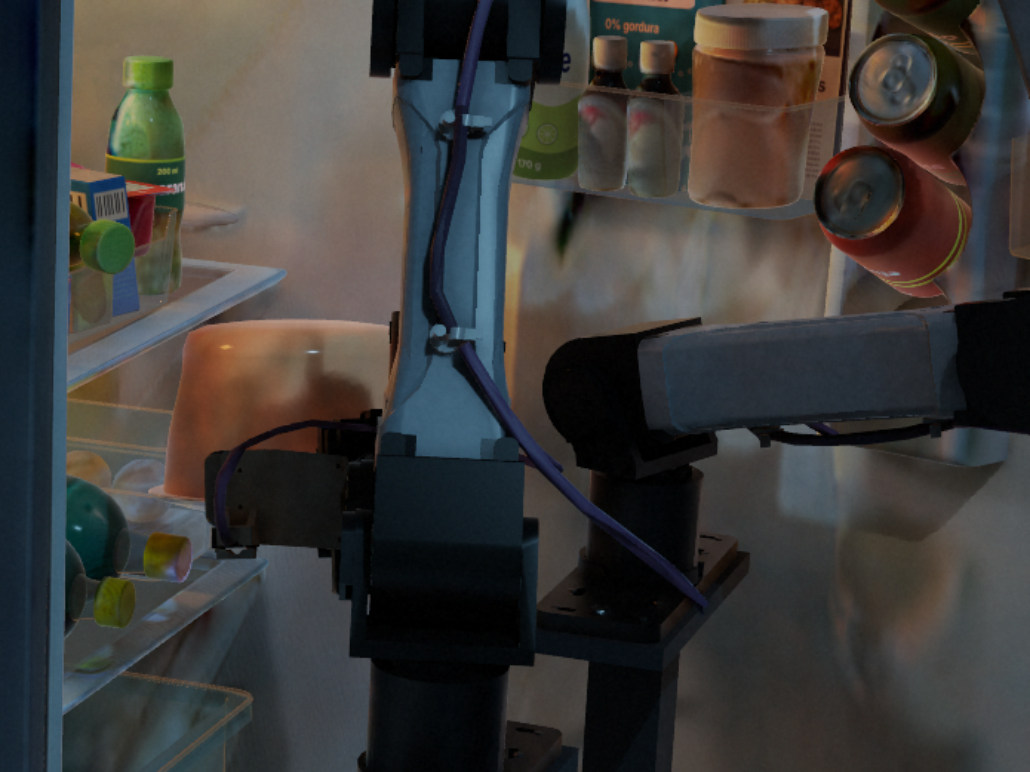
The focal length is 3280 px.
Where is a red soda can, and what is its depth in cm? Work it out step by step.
Pixel: (888, 202)
Edges: (859, 263), (924, 170)
Span in pixels = √((924 − 859)² + (263 − 170)²) = 113 px
Physical span ≈ 6.5 cm
Depth = focal length × physical span ÷ span in pixels = 3280 × 6.5 ÷ 113 = 188.7 cm
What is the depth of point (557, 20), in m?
1.519
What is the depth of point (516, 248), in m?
2.152
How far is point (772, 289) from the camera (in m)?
2.049
